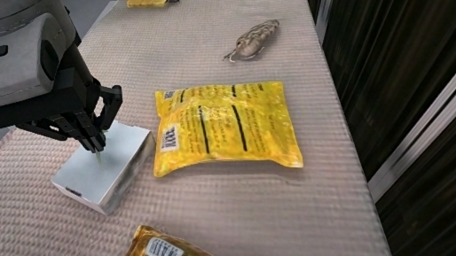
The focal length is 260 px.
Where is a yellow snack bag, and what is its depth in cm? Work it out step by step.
Location: (215, 138)
Edge pixels: (158, 132), (291, 123)
Size in the image = sqrt((291 - 158)**2 + (132 - 123)**2) = 133 px
True size ~ 21.5 cm
Distance from the camera = focal length * true size / size in the image = 260 * 21.5 / 133 = 42.0 cm
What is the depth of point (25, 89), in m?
0.18
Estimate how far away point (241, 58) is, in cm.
57.3
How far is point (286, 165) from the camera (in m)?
0.37
